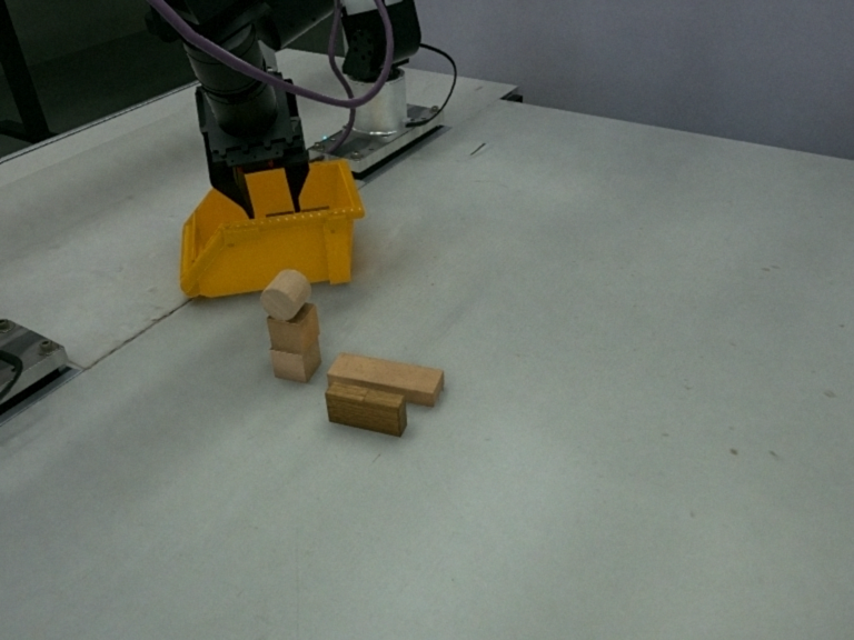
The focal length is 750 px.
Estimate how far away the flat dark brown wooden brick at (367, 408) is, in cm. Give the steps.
True size ≈ 6.3 cm
Edge pixels: (325, 400), (406, 417)
Apparent size = sqrt((406 - 325)^2 + (417 - 400)^2) = 83 px
Distance = focal length * true size / apparent size = 750 * 6.3 / 83 = 56.9 cm
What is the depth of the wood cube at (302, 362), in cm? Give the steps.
True size ≈ 4.0 cm
Edge pixels: (273, 369), (321, 358)
Apparent size = sqrt((321 - 273)^2 + (369 - 358)^2) = 49 px
Distance = focal length * true size / apparent size = 750 * 4.0 / 49 = 61.2 cm
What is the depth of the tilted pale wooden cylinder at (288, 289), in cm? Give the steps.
True size ≈ 4.1 cm
Edge pixels: (269, 315), (301, 274)
Apparent size = sqrt((301 - 269)^2 + (315 - 274)^2) = 52 px
Distance = focal length * true size / apparent size = 750 * 4.1 / 52 = 59.1 cm
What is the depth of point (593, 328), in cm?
66.9
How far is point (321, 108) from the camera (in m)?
1.141
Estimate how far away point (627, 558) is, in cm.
47.3
